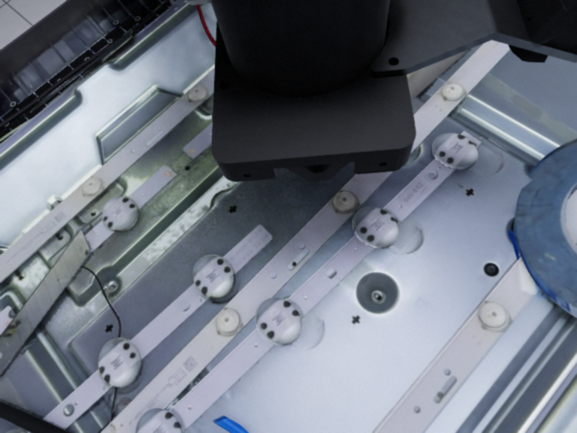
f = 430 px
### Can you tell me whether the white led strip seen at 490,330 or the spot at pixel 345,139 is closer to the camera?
the spot at pixel 345,139

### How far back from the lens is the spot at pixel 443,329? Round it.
24 centimetres

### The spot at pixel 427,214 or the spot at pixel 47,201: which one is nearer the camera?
the spot at pixel 427,214

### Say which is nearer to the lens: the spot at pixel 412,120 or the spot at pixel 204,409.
the spot at pixel 412,120

